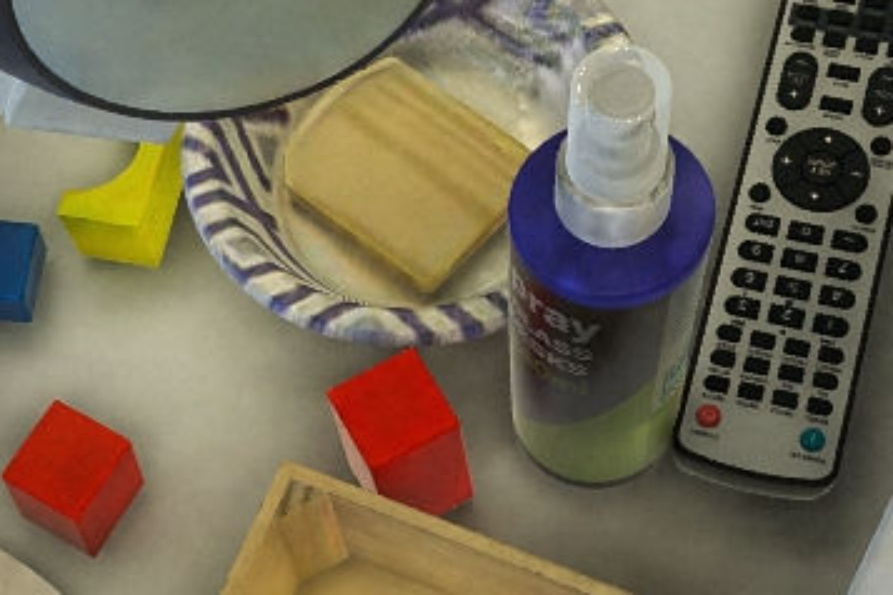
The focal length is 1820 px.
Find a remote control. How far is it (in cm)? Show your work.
Location: (814, 298)
Opposite edges: (735, 183), (892, 222)
Span in pixels = √((892 - 735)² + (222 - 183)²) = 162 px
Physical span ≈ 4.9 cm
Distance = focal length · physical span / span in pixels = 1820 · 4.9 / 162 = 55.0 cm
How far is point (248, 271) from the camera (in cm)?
56.5
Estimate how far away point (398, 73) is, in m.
0.619
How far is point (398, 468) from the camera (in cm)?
52.0
